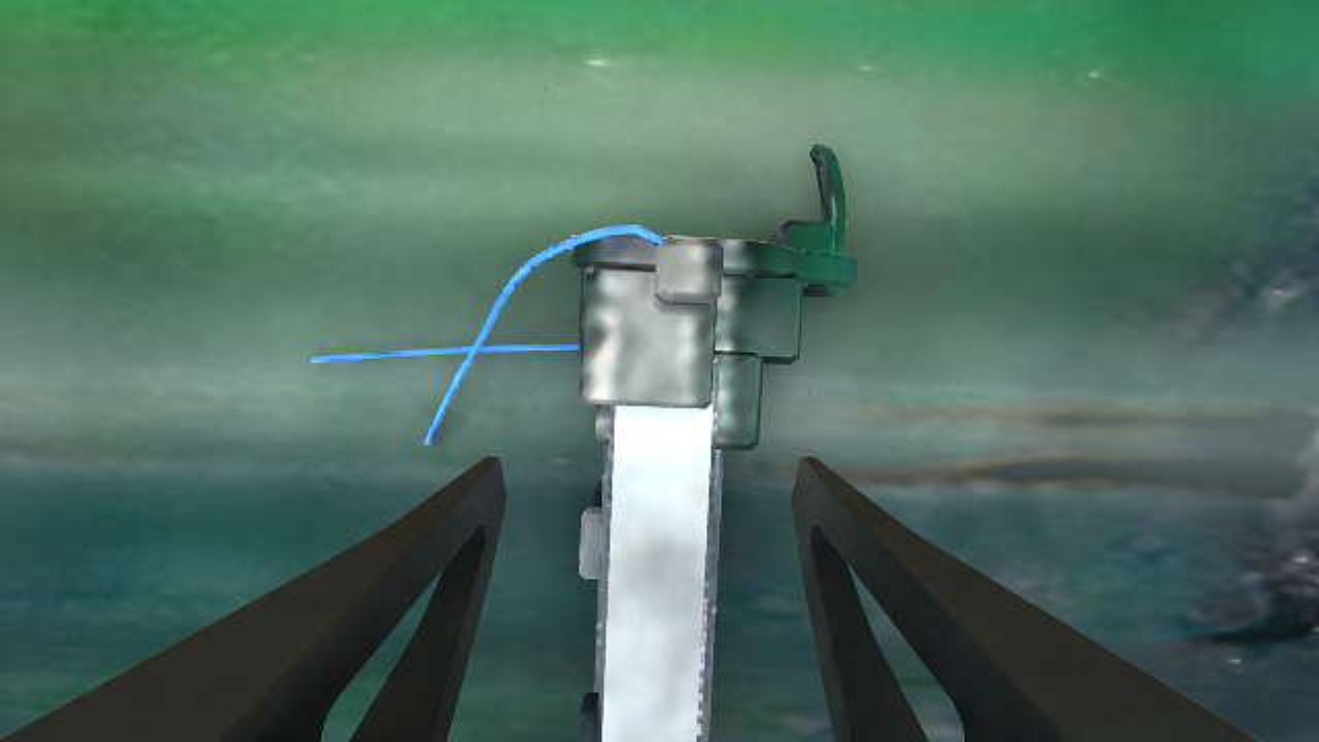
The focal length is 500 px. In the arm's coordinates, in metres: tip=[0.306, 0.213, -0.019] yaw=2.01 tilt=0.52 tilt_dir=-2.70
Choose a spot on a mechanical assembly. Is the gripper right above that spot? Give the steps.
Mechanical assembly: at (701, 326)
Where the gripper would land: (650, 462)
Error right in the image ~ 0.012 m
Error up in the image ~ 0.035 m
Image right, in the arm's axes = (cos(yaw), sin(yaw)) = (cos(2.01), sin(2.01)) = (-0.425, 0.905)
Image up, in the arm's axes = (-sin(yaw), cos(yaw)) = (-0.905, -0.425)
Move = error right * image right + error up * image up = 0.012 * (-0.425, 0.905) + 0.035 * (-0.905, -0.425) = (-0.037, -0.004) m
Target = tip + move = (0.306, 0.213) + (-0.037, -0.004) = (0.269, 0.209) m
Distance to move = sqrt((-0.037)**2 + (-0.004)**2) = 0.037 m
Lined up (within 0.02 m)? 0.037 >= 0.02, so no
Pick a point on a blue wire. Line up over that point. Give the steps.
Blue wire: at (590, 238)
Where the gripper would land: (650, 462)
Error right in the image ~ -0.015 m
Error up in the image ~ 0.055 m
Image right, in the arm's axes = (cos(yaw), sin(yaw)) = (cos(2.01), sin(2.01)) = (-0.425, 0.905)
Image up, in the arm's axes = (-sin(yaw), cos(yaw)) = (-0.905, -0.425)
Move = error right * image right + error up * image up = -0.015 * (-0.425, 0.905) + 0.055 * (-0.905, -0.425) = (-0.043, -0.037) m
Target = tip + move = (0.306, 0.213) + (-0.043, -0.037) = (0.263, 0.176) m
Distance to move = sqrt((-0.043)**2 + (-0.037)**2) = 0.057 m
Lined up before the move (within 0.02 m)? 0.057 >= 0.02, so no
